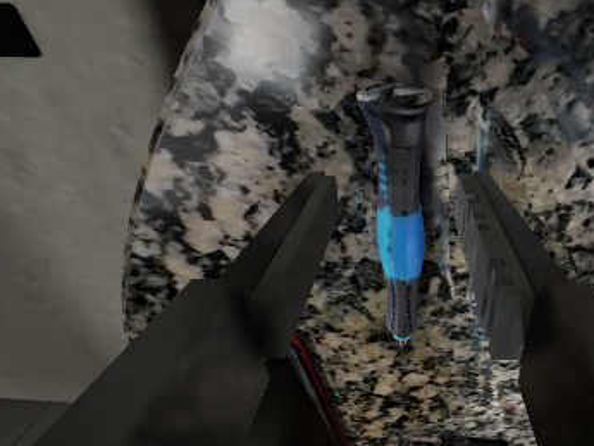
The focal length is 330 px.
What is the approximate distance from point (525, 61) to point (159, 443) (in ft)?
0.30

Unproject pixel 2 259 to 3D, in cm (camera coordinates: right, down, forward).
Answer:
(-35.7, 4.5, 58.5)

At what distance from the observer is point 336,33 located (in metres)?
0.08

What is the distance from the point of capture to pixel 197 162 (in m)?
0.11

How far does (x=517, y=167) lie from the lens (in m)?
0.08

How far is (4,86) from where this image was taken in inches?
15.83

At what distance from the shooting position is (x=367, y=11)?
2.81 inches

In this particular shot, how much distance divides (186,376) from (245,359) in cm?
1.1

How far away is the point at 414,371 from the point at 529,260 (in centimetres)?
13.6

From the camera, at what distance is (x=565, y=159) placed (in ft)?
0.24

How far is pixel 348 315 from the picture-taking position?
13.9cm

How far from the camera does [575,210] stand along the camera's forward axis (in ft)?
0.26

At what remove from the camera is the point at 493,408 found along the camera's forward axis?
160 millimetres

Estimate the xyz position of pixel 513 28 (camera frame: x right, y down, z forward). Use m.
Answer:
(0.050, -0.045, 0.062)

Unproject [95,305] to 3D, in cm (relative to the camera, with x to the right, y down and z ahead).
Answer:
(-26.8, 12.1, 61.3)
